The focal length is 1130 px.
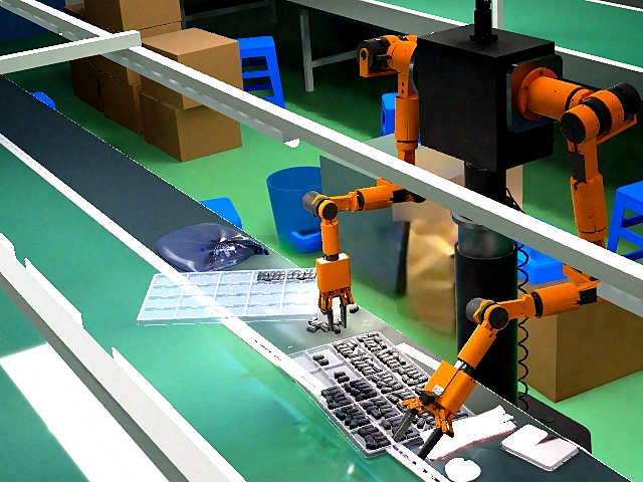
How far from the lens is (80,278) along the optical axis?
3434 millimetres

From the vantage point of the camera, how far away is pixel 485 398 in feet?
8.75

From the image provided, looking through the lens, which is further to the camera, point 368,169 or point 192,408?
point 192,408

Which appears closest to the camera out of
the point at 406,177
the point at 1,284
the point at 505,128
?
the point at 1,284

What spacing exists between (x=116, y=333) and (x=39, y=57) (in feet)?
2.85

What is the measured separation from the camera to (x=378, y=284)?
4809mm

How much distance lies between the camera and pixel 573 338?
3.87 meters

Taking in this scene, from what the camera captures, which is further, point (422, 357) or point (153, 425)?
point (422, 357)

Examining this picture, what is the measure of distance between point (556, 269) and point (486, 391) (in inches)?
51.93

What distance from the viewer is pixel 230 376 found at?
2838 mm

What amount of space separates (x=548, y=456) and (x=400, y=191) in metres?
0.87

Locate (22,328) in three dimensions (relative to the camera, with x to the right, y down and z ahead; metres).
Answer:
(-0.834, 0.245, 3.156)

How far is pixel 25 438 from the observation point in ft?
8.67

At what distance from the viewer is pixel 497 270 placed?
2.76m

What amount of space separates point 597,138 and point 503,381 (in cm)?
78.6

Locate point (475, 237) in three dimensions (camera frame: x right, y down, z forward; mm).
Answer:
(374, -9, 2740)

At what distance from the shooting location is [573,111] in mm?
2301
